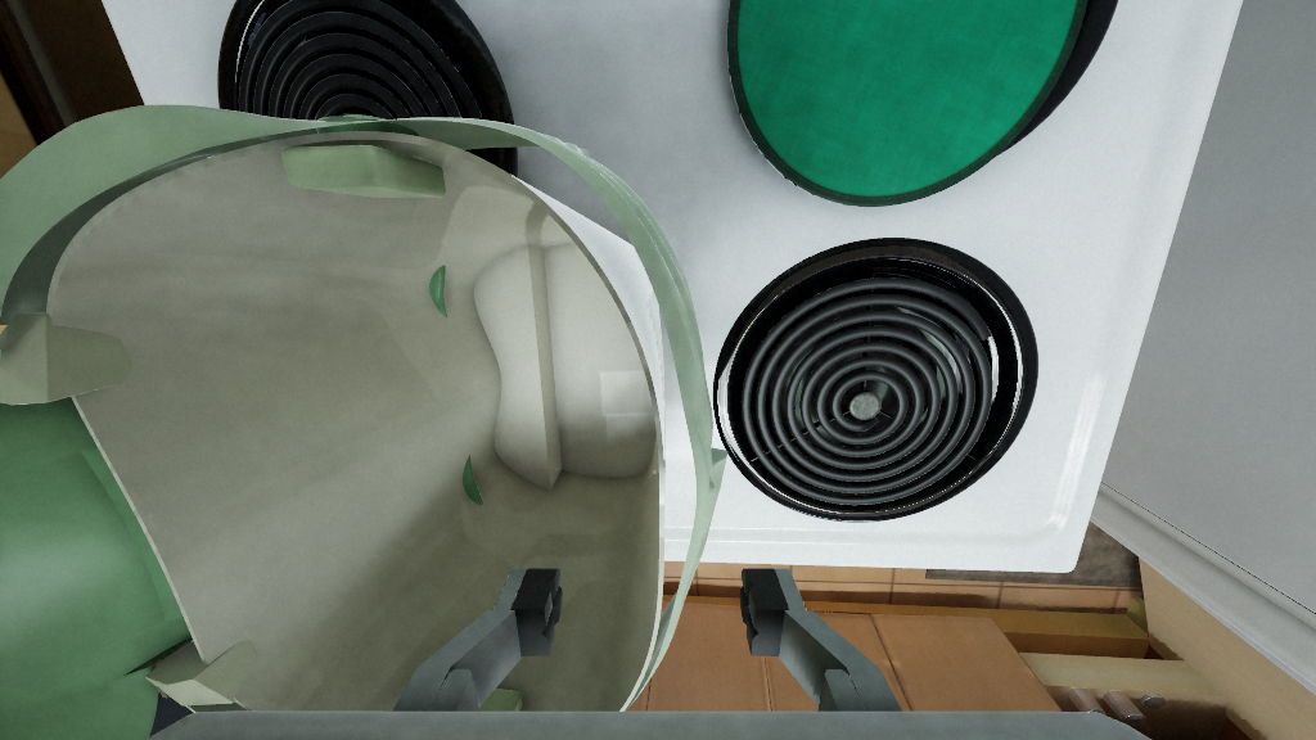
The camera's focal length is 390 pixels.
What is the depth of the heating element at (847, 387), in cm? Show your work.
True size ≈ 18.8 cm
Endpoints: (746, 371), (989, 410)
Apparent size = √((989 − 746)² + (410 − 371)²) = 246 px
Depth = focal length × true size / apparent size = 390 × 18.8 / 246 = 29.8 cm
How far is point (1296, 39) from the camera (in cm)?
34.5
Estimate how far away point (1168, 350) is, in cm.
45.2
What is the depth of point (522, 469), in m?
0.35
